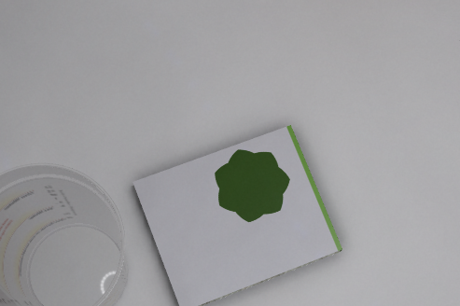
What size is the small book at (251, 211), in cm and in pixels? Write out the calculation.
Real span ≈ 11.8 cm
Opposite edges: (157, 247), (317, 187)
Apparent span = √((317 − 157)² + (247 − 187)²) = 171 px
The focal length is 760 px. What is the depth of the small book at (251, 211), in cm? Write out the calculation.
Depth = focal length × real span / apparent span = 760 × 11.8 / 171 = 52.4 cm
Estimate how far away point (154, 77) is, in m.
0.553
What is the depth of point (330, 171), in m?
0.551
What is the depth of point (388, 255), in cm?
54.3
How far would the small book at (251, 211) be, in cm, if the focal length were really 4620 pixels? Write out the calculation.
Depth = focal length × real span / apparent span = 4620 × 11.8 / 171 = 318.8 cm
